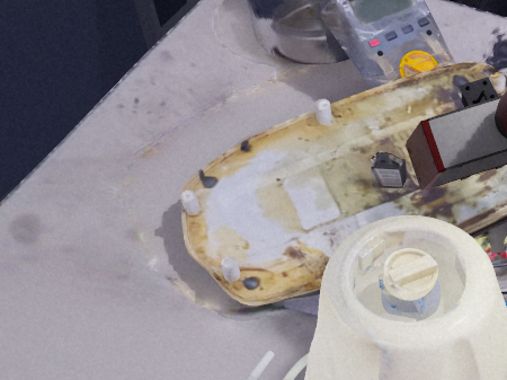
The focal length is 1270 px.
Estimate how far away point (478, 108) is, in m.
1.004
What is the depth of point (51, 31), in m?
2.461
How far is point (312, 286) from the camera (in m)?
1.186
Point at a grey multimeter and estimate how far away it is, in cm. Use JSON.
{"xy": [380, 12], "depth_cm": 132.1}
